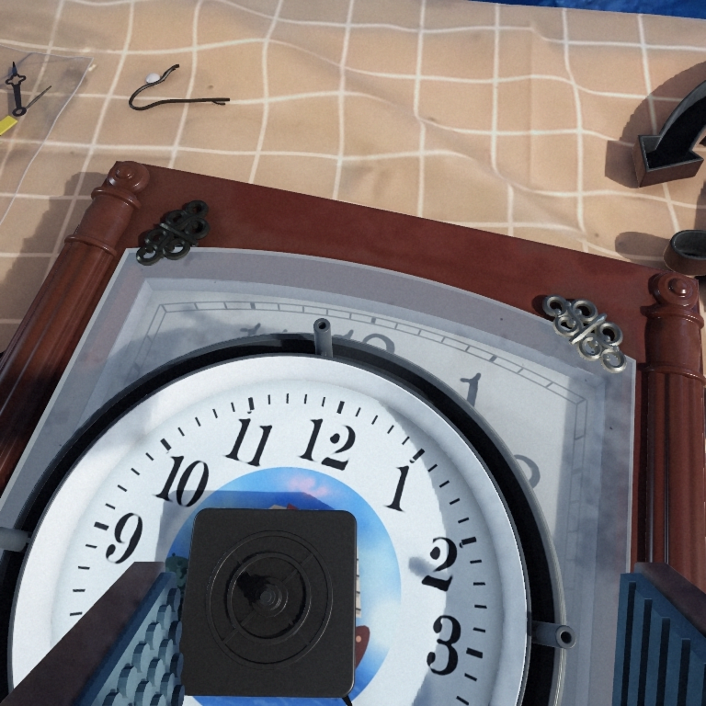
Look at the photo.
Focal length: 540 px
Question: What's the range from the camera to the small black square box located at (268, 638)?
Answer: The depth is 17.1 cm.

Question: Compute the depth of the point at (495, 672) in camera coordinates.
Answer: Around 18.2 cm.

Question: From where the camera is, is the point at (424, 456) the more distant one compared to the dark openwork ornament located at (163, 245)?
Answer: No

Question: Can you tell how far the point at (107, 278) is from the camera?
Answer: Close to 25.2 cm.

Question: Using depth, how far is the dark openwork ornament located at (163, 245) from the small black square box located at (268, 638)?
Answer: Estimated: 17.3 cm.

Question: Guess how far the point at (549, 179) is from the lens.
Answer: 32.2 cm, roughly.

